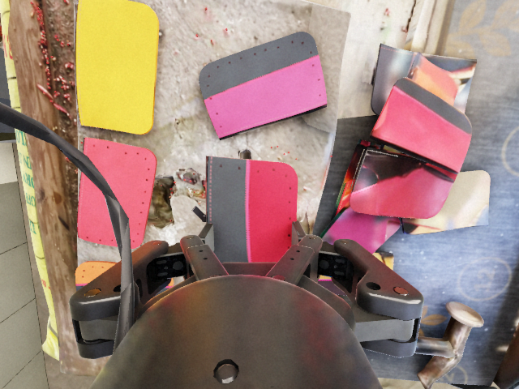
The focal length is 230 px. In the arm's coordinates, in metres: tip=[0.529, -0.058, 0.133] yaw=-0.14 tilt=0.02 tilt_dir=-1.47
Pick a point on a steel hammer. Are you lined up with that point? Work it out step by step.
Steel hammer: pixel (443, 354)
Spot straight below the gripper: (254, 203)
Gap right in the picture: about 0.263 m
Gap up in the picture: about -0.218 m
Picture right, in the arm's axes = (cos(yaw), sin(yaw)) = (cos(-0.14), sin(-0.14)) = (0.990, -0.140)
Picture up, in the arm's axes = (-sin(yaw), cos(yaw)) = (0.140, 0.990)
Move = gap right * picture right + gap up * picture up = 0.263 * (0.990, -0.140) + (-0.218) * (0.140, 0.990) = (0.230, -0.253) m
Goal = tip + move = (0.529, -0.058) + (0.230, -0.253) = (0.759, -0.311) m
Distance to move = sqrt(0.230^2 + (-0.253)^2) = 0.342 m
Lined up (within 0.02 m)? 0.342 >= 0.02, so no
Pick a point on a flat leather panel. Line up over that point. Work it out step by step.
Flat leather panel: pixel (384, 172)
Spot straight below the gripper: (254, 203)
Gap right in the picture: about 0.140 m
Gap up in the picture: about 0.041 m
Picture right, in the arm's axes = (cos(yaw), sin(yaw)) = (cos(-0.14), sin(-0.14)) = (0.990, -0.140)
Picture up, in the arm's axes = (-sin(yaw), cos(yaw)) = (0.140, 0.990)
Move = gap right * picture right + gap up * picture up = 0.140 * (0.990, -0.140) + 0.041 * (0.140, 0.990) = (0.144, 0.021) m
Goal = tip + move = (0.529, -0.058) + (0.144, 0.021) = (0.673, -0.037) m
Distance to move = sqrt(0.144^2 + 0.021^2) = 0.146 m
Lined up to begin with (within 0.02 m)? 0.146 >= 0.02, so no
